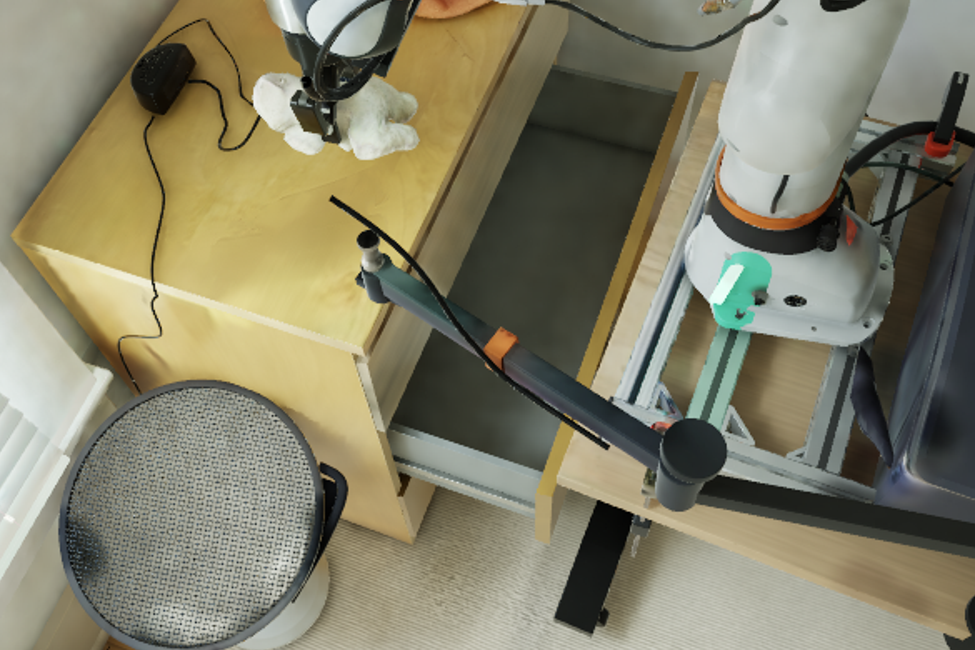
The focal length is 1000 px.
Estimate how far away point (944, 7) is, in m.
1.47
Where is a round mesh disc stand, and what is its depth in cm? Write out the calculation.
Position in the image: (130, 575)
Opposite edges: (63, 491), (326, 546)
Span in pixels = √((326 - 63)² + (546 - 491)²) = 269 px
Physical span ≈ 38.5 cm
Depth = focal length × physical span / span in pixels = 1000 × 38.5 / 269 = 143.1 cm
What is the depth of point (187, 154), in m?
1.31
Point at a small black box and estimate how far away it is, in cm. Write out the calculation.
Position in the image: (155, 89)
Opposite edges: (140, 104), (181, 43)
Span in pixels = √((181 - 140)² + (104 - 43)²) = 73 px
Physical span ≈ 10.2 cm
Depth = focal length × physical span / span in pixels = 1000 × 10.2 / 73 = 139.7 cm
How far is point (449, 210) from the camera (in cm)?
132.9
